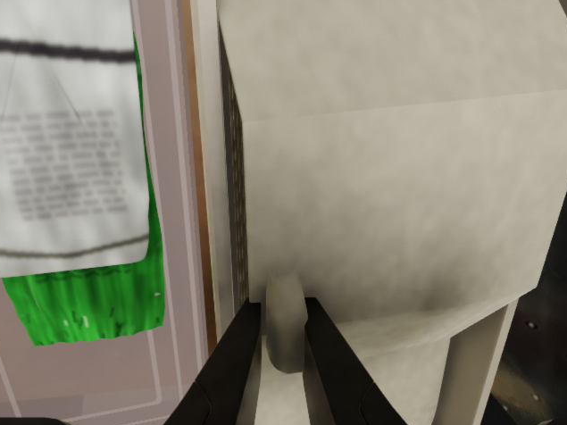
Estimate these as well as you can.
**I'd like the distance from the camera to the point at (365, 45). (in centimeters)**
Depth: 11.0 centimeters.

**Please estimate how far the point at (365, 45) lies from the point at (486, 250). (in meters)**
I'd say 0.069 meters.

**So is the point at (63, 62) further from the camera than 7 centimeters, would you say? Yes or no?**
yes

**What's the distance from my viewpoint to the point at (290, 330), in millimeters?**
It's about 113 millimeters away.

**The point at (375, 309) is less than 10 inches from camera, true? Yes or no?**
yes

